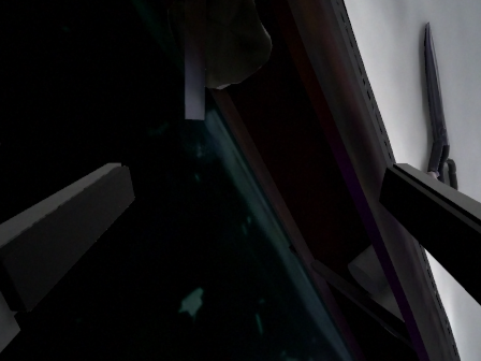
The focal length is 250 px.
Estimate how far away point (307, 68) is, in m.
0.327
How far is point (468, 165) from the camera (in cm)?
45.0
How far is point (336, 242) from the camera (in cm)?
123.6
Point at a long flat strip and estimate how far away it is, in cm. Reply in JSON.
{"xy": [192, 18], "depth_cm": 73.4}
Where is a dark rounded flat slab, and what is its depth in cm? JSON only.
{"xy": [236, 12], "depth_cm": 78.6}
